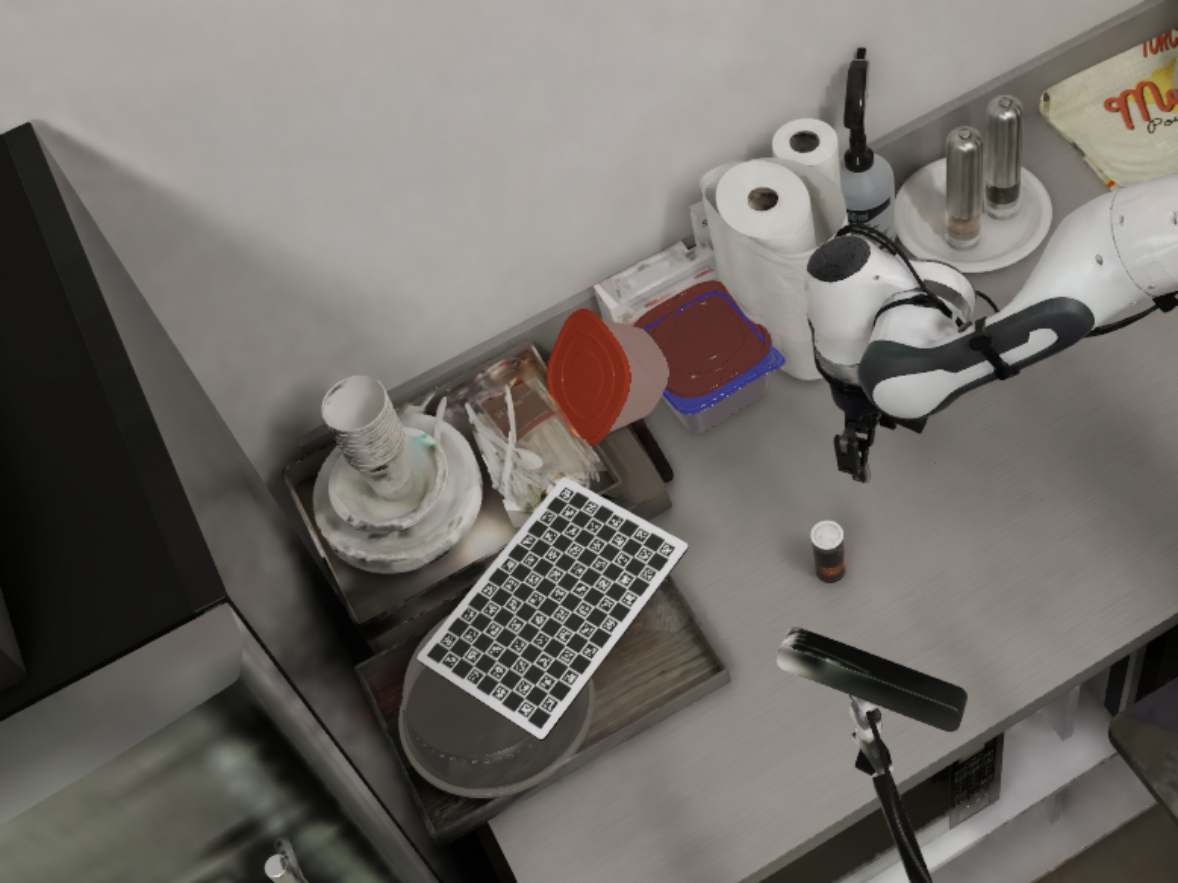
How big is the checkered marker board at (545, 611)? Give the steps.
True size ≈ 30.0 cm
Opposite edges: (478, 701), (622, 509)
Size in pixels = sqrt((622 - 478)^2 + (701 - 509)^2) = 240 px
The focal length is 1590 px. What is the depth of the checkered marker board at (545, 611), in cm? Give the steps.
Distance from the camera = focal length * true size / size in pixels = 1590 * 30.0 / 240 = 198.8 cm
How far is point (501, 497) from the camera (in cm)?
205.6
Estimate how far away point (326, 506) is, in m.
2.114
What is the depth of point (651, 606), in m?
2.041
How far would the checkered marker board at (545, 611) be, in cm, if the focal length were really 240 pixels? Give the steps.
Distance from the camera = focal length * true size / size in pixels = 240 * 30.0 / 240 = 30.0 cm
